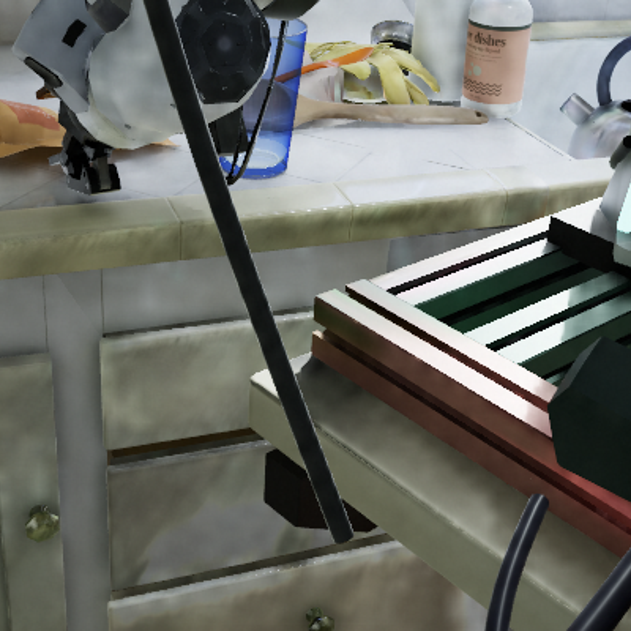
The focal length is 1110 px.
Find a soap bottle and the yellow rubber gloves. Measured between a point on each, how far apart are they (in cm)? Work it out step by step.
Soap bottle: pixel (492, 71), depth: about 117.9 cm
Yellow rubber gloves: pixel (358, 87), depth: about 120.8 cm
Offset across the image: about 14.2 cm
Depth offset = 120.8 - 117.9 = 2.9 cm
Distance = sqrt(offset across the image^2 + depth offset^2) = sqrt(14.2^2 + 2.9^2) = 14.5 cm
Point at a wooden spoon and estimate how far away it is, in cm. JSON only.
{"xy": [455, 114], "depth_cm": 118.3}
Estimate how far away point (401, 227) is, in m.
1.00
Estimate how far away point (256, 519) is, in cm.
110.2
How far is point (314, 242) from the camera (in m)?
0.97
